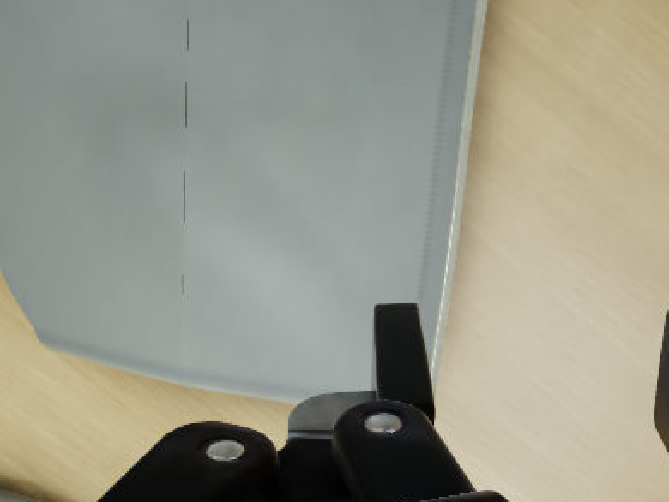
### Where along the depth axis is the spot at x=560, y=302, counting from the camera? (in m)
Approx. 0.286 meters

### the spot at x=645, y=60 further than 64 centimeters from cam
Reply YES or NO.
NO

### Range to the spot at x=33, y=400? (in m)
Approx. 0.334 meters

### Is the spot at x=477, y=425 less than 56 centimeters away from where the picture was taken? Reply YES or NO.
YES

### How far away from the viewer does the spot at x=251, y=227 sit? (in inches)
Approx. 11.2 inches

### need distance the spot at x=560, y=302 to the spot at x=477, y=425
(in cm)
Approx. 4.6 centimeters

